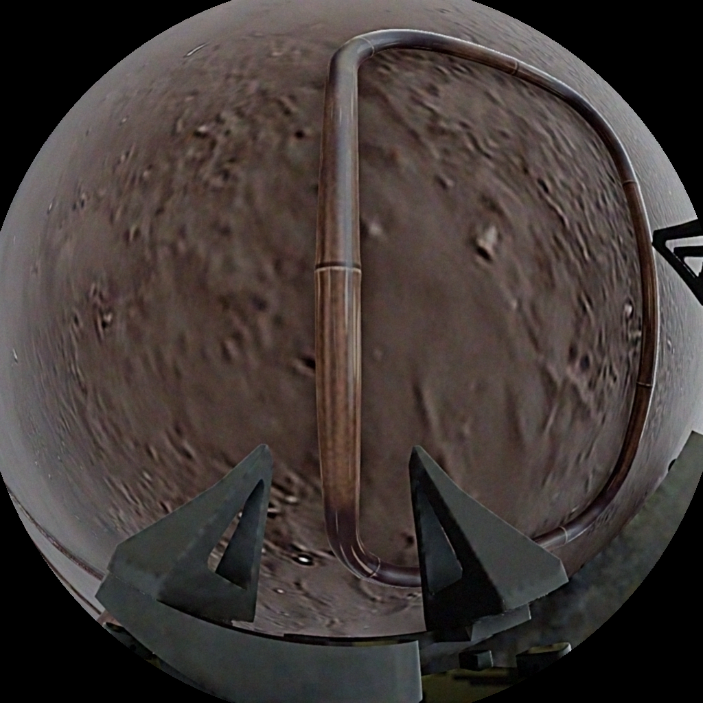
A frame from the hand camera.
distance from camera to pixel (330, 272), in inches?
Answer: Around 4.3 in.
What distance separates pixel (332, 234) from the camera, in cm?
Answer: It's about 10.8 cm away.
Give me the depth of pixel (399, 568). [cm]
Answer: Maybe 14.5 cm.
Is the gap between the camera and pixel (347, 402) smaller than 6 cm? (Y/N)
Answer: N.
